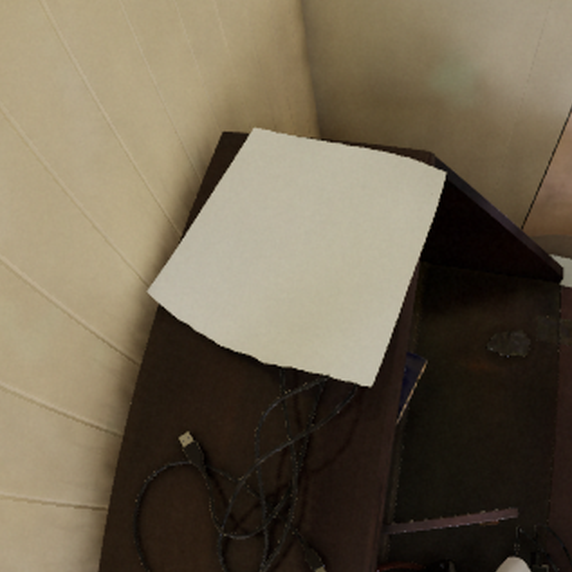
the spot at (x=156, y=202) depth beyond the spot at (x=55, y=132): 18.8 cm
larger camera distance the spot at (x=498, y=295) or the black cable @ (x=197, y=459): The spot at (x=498, y=295)
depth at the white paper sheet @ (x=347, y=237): 55.8 cm
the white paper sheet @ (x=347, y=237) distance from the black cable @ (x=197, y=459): 27.1 cm
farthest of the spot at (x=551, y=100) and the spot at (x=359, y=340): The spot at (x=551, y=100)
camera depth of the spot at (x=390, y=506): 67.5 cm
